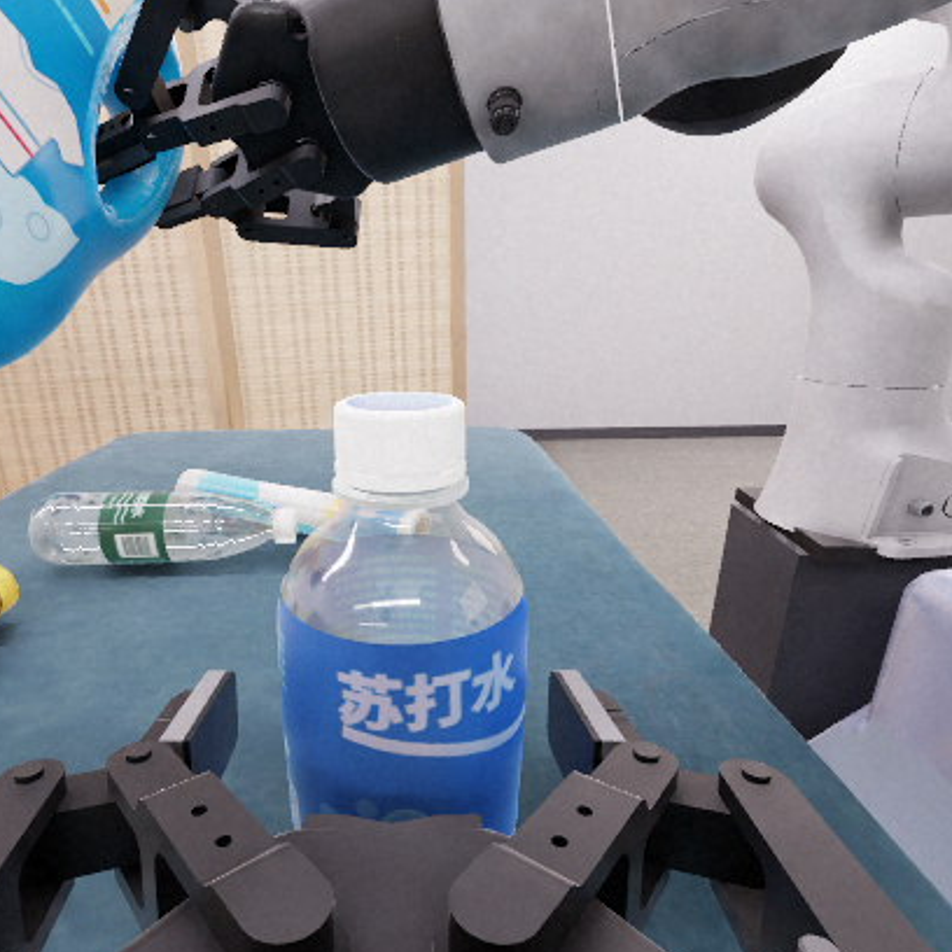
Input: Give your best guess for how wide the clear bottle at <110, 535> is.
a. 6.1 cm b. 8.7 cm
Output: a.
Input: Report the longest visible dimension of the clear bottle at <110, 535>.
a. 20.5 cm b. 13.0 cm
Output: a.
